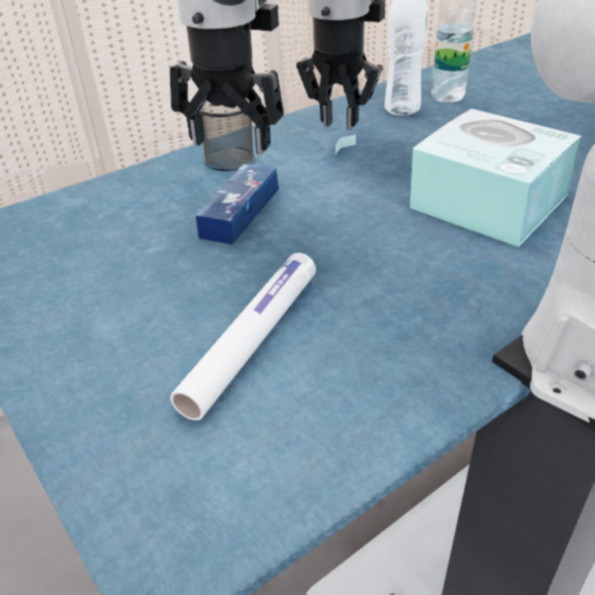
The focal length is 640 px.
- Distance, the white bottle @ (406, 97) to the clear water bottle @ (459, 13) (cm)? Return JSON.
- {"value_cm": 16.2}
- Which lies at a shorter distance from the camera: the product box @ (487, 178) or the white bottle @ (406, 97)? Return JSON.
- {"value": "product box"}
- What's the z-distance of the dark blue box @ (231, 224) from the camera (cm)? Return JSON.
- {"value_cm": 83.8}
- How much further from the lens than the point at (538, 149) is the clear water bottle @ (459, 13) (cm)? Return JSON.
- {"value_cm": 26.7}
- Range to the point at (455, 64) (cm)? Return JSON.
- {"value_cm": 115.4}
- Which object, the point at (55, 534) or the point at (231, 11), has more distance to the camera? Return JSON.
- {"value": "point at (55, 534)"}
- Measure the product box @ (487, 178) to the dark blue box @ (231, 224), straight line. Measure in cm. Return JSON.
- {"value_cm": 33.2}
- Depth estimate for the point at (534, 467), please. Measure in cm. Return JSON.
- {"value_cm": 70.5}
